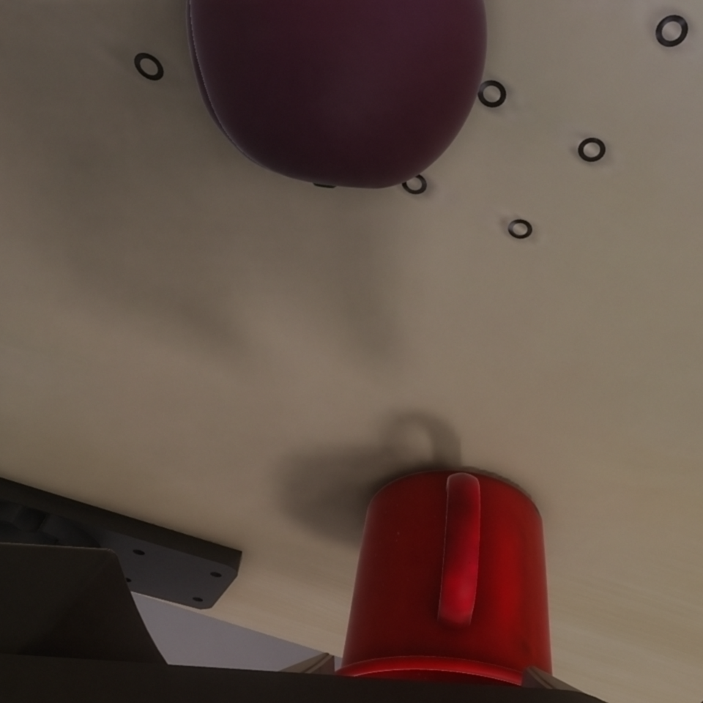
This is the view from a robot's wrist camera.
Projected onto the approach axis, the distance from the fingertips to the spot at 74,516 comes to 0.124 m.
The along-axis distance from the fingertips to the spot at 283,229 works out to 0.064 m.
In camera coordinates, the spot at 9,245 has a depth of 0.185 m.
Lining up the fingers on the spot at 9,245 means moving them 0.130 m left and 0.088 m up.
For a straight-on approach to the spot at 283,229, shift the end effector 0.044 m left and 0.095 m up.
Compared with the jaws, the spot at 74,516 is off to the left.
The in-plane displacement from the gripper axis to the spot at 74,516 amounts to 0.172 m left and 0.053 m down.
